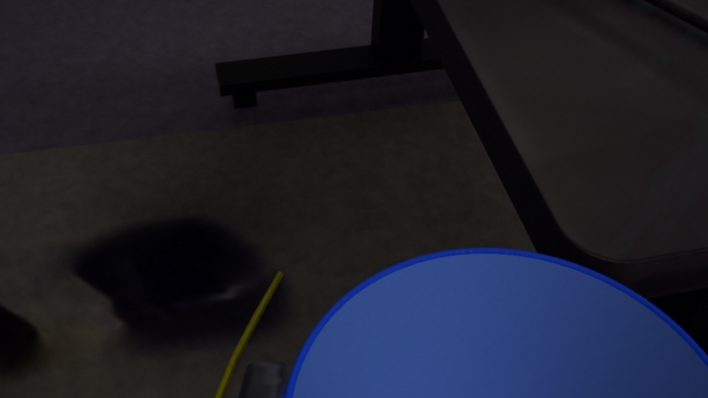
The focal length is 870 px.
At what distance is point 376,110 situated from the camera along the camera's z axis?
5.037 ft

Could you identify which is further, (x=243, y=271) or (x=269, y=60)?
(x=269, y=60)

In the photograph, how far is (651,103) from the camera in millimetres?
295

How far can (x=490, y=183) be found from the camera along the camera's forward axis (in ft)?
4.647

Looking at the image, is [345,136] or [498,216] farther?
[345,136]

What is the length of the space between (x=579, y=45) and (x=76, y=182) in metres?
1.190

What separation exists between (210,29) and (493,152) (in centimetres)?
146.5

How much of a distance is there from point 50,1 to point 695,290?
146.9cm

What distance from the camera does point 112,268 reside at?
4.141 ft

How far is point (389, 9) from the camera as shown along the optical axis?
1.417 metres

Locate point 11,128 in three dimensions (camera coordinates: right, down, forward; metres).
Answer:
(-0.586, -0.121, 1.467)

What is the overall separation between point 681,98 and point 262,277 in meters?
1.006

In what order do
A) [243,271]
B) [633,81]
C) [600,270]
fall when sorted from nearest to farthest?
[600,270] < [633,81] < [243,271]

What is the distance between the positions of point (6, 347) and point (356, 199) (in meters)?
0.559

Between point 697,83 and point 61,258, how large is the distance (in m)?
1.121

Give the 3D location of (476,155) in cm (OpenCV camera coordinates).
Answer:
(20.7, -7.3, 146.3)

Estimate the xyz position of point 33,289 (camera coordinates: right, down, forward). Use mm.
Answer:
(-458, 130, 1230)

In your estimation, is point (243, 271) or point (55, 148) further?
point (55, 148)

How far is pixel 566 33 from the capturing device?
0.321 metres

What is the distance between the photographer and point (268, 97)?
5.085ft

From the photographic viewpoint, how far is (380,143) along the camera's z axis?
1475 millimetres

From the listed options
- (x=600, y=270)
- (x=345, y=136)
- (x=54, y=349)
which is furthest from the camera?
(x=345, y=136)

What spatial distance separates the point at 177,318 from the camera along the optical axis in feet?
3.951
